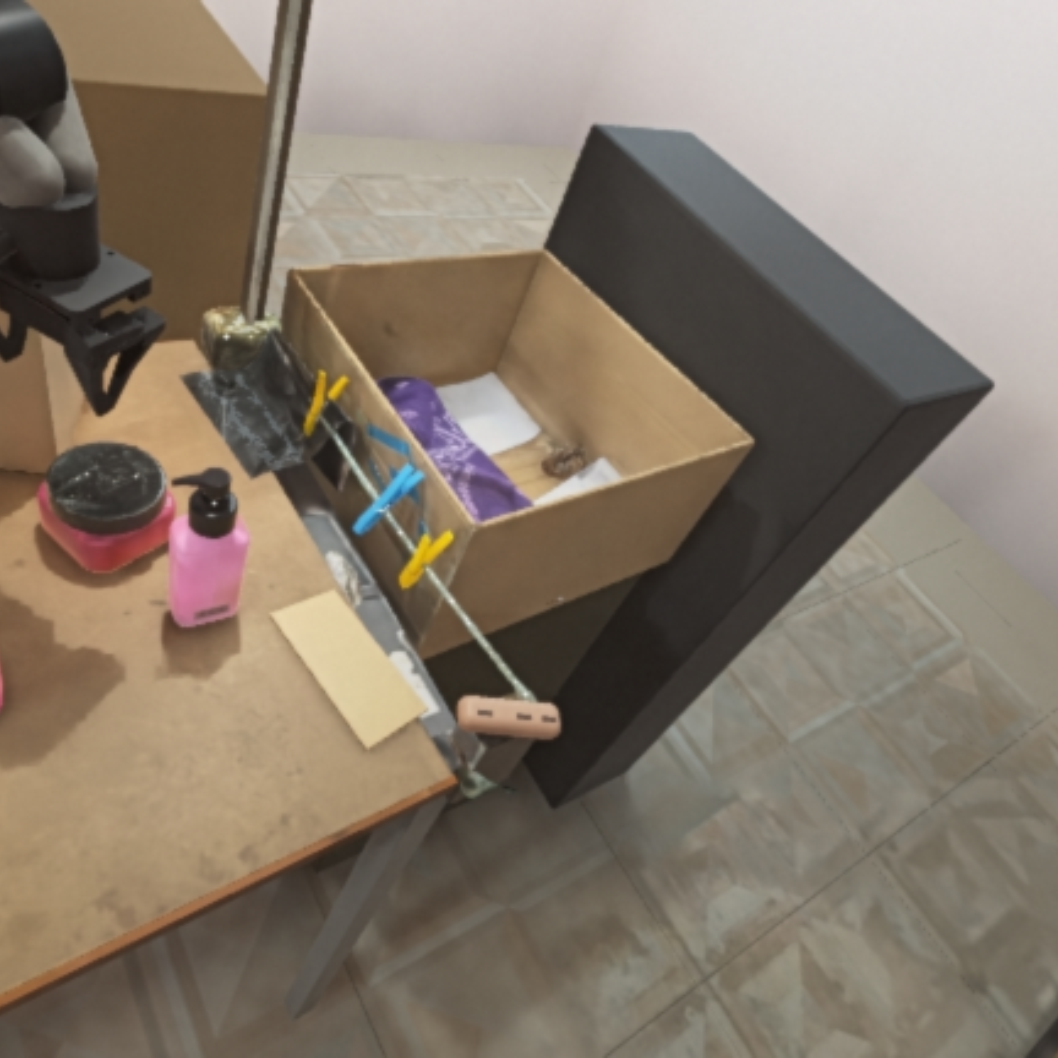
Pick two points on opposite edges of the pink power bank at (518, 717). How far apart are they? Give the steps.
Physical size ≈ 8.8 cm
Endpoints: (458, 712), (560, 722)
Apparent size = √((560 - 458)² + (722 - 712)²) = 102 px
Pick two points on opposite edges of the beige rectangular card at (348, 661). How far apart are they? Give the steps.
Physical size ≈ 6.6 cm
Endpoints: (318, 683), (376, 641)
Apparent size = √((376 - 318)² + (683 - 641)²) = 72 px
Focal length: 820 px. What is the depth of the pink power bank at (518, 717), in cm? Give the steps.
Depth = focal length × physical size / apparent size = 820 × 8.8 / 102 = 70.7 cm
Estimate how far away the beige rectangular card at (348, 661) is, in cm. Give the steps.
Depth = focal length × physical size / apparent size = 820 × 6.6 / 72 = 75.2 cm
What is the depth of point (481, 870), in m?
1.579
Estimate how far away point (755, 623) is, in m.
1.356
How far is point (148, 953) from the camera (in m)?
1.322
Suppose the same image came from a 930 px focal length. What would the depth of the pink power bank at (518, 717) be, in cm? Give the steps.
Depth = focal length × physical size / apparent size = 930 × 8.8 / 102 = 80.2 cm
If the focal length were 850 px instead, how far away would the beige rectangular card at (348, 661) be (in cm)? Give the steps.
Depth = focal length × physical size / apparent size = 850 × 6.6 / 72 = 77.9 cm
